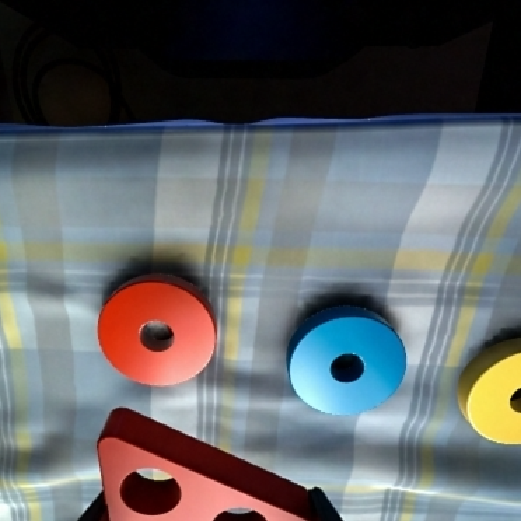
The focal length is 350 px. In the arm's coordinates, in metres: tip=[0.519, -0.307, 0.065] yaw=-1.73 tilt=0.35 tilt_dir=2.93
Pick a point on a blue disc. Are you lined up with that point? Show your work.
Blue disc: at (345, 322)
Where the gripper would land: (224, 353)
Error right in the image ~ 0.045 m
Error up in the image ~ 0.018 m
Image right, in the arm's axes = (cos(yaw), sin(yaw)) = (cos(-1.73), sin(-1.73)) = (-0.159, -0.987)
Image up, in the arm's axes = (-sin(yaw), cos(yaw)) = (0.987, -0.159)
Move = error right * image right + error up * image up = 0.045 * (-0.159, -0.987) + 0.018 * (0.987, -0.159) = (0.011, -0.047) m
New position = tip + move = (0.519, -0.307) + (0.011, -0.047) = (0.530, -0.354) m
Distance to move = sqrt(0.011**2 + (-0.047)**2) = 0.048 m
Lined up (within 0.02 m)? 0.048 >= 0.02, so no
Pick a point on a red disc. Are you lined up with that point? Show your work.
Red disc: at (137, 359)
Where the gripper would land: (224, 353)
Error right in the image ~ -0.033 m
Error up in the image ~ 0.002 m
Image right, in the arm's axes = (cos(yaw), sin(yaw)) = (cos(-1.73), sin(-1.73)) = (-0.159, -0.987)
Image up, in the arm's axes = (-sin(yaw), cos(yaw)) = (0.987, -0.159)
Move = error right * image right + error up * image up = -0.033 * (-0.159, -0.987) + 0.002 * (0.987, -0.159) = (0.007, 0.032) m
New position = tip + move = (0.519, -0.307) + (0.007, 0.032) = (0.526, -0.275) m
Distance to move = sqrt(0.007**2 + 0.032**2) = 0.033 m
Lined up (within 0.02 m)? 0.033 >= 0.02, so no
